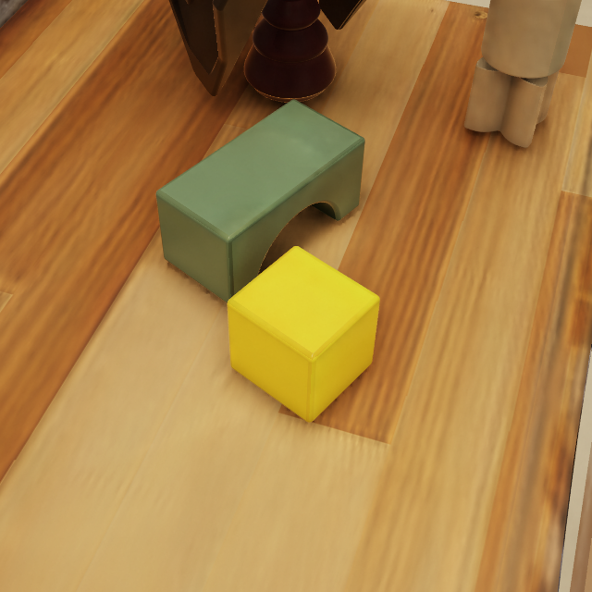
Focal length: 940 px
Estimate the camera's range to the dark red tiered cone seen at (291, 45). Use mm. Tell me briefly. Answer: 332 millimetres from the camera.
Estimate the camera's range to the cross shaped block seen at (511, 110). Use mm. Tell me briefly. Answer: 325 millimetres from the camera.
Estimate the camera's range to the point at (297, 193). Use mm. Tell me briefly. Answer: 273 millimetres from the camera.
Estimate the camera's range to the point at (503, 28). Use mm. Tell me briefly. Answer: 304 millimetres from the camera.
